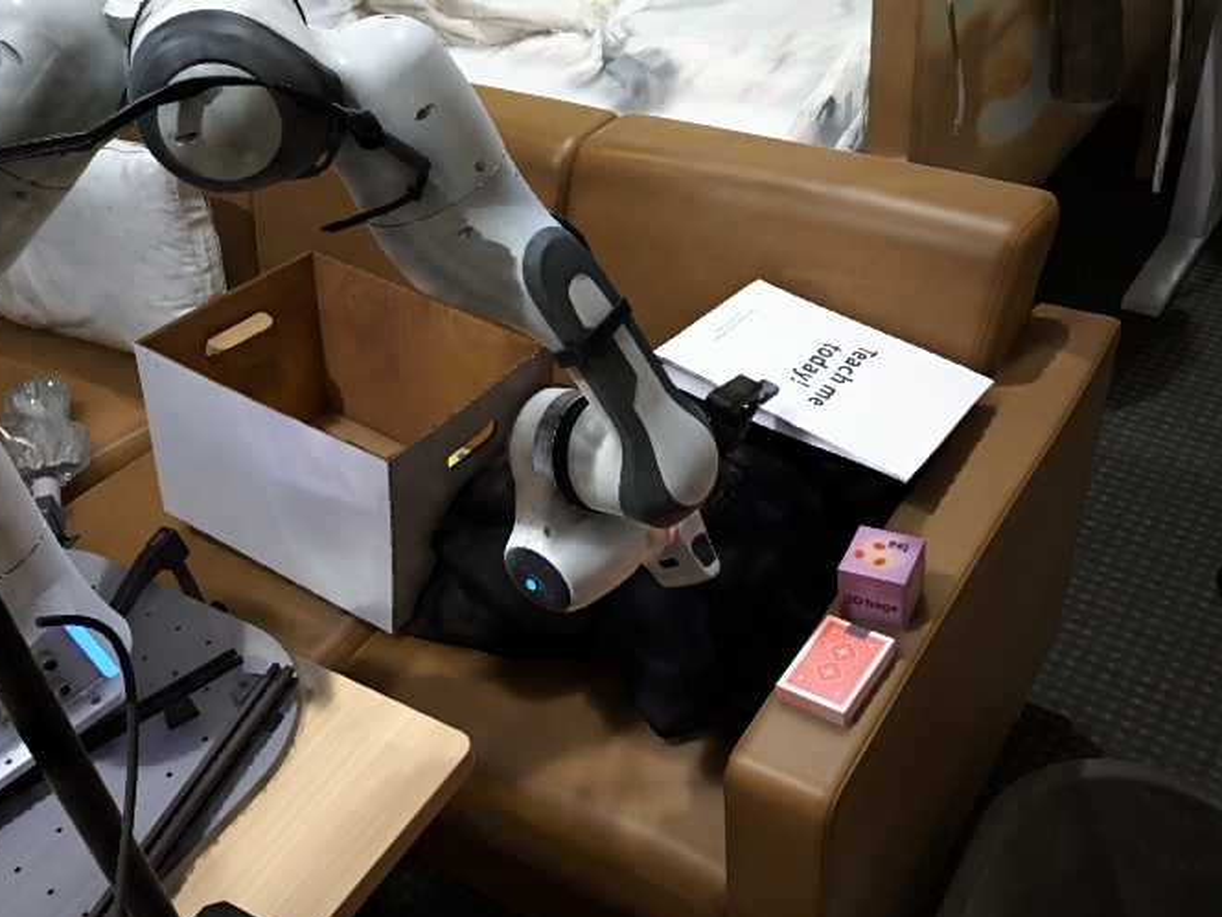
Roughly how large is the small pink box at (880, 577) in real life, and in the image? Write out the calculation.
Physical span ≈ 8.3 cm
Edge pixels: (870, 620), (892, 532)
Span in pixels = sqrt((892 - 870)^2 + (620 - 532)^2) = 91 px
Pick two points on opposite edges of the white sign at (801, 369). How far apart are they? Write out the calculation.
Physical span ≈ 30.0 cm
Edge pixels: (693, 324), (949, 432)
Span in pixels = sqrt((949 - 693)^2 + (432 - 324)^2) = 278 px
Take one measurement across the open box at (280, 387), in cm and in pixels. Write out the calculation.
Physical span ≈ 42.3 cm
Edge pixels: (165, 325), (461, 486)
Span in pixels = sqrt((461 - 165)^2 + (486 - 325)^2) = 337 px
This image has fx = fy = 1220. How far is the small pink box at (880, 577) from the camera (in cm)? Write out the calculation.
Depth = focal length * physical span / span in pixels = 1220 * 8.3 / 91 = 111.3 cm
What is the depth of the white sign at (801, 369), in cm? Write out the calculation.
Depth = focal length * physical span / span in pixels = 1220 * 30.0 / 278 = 131.7 cm
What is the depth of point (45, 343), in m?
2.065
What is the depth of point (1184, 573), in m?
2.074
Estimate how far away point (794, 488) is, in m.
1.340
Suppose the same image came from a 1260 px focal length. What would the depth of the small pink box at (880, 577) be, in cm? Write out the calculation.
Depth = focal length * physical span / span in pixels = 1260 * 8.3 / 91 = 114.9 cm
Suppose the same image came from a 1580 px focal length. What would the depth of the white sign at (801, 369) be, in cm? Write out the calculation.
Depth = focal length * physical span / span in pixels = 1580 * 30.0 / 278 = 170.5 cm
